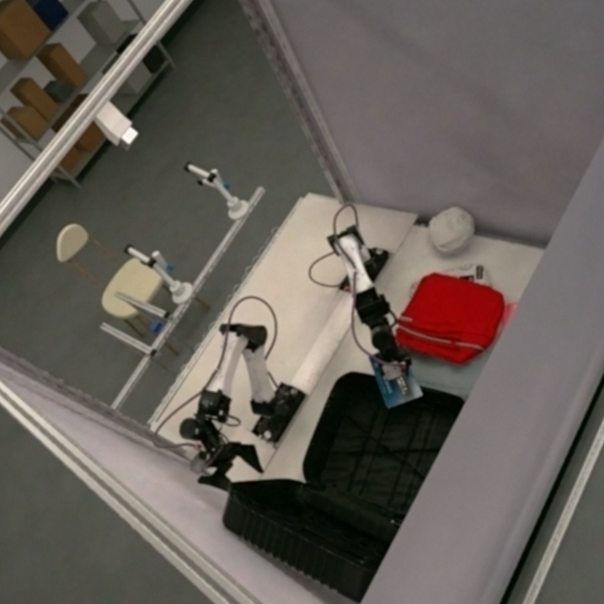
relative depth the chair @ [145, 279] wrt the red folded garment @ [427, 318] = 4.4 feet
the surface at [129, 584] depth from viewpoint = 8.3 feet
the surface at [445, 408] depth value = 5.1 feet
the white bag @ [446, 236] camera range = 5.9 feet
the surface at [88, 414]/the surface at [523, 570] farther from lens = the surface at [523, 570]
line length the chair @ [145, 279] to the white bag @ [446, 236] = 6.1 feet
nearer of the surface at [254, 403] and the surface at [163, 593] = the surface at [254, 403]
